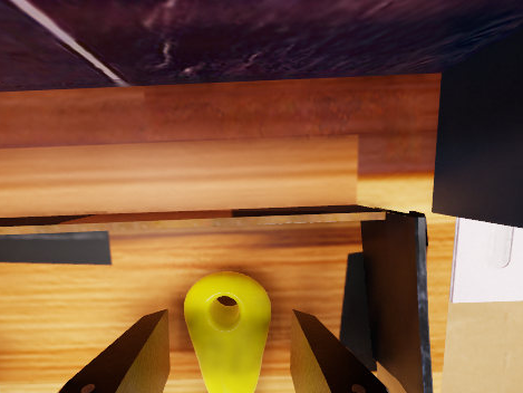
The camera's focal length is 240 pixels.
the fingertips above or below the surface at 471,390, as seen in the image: Above
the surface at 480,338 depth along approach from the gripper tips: 111 mm
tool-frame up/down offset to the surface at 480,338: Down: 76 mm
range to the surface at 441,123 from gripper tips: 110 mm
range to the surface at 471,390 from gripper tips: 270 mm
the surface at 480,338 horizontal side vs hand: Right
